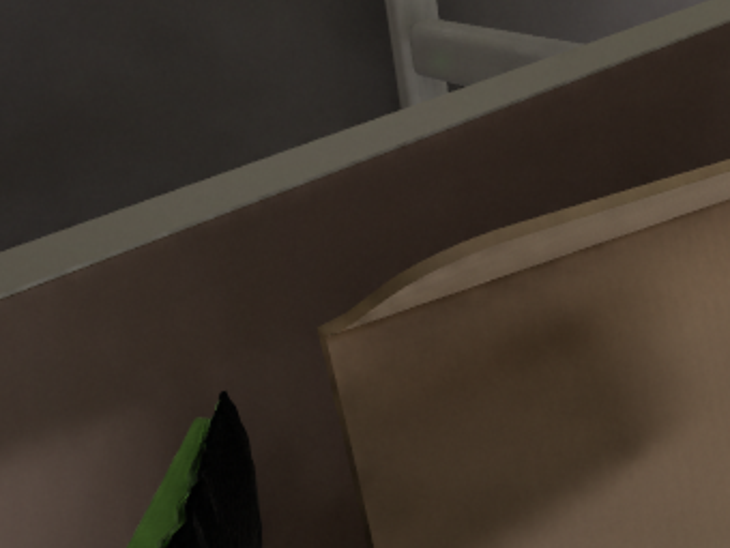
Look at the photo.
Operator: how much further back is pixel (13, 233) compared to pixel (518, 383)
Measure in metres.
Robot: 0.927
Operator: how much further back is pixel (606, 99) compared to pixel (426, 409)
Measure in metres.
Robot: 0.092
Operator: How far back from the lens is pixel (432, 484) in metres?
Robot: 0.146
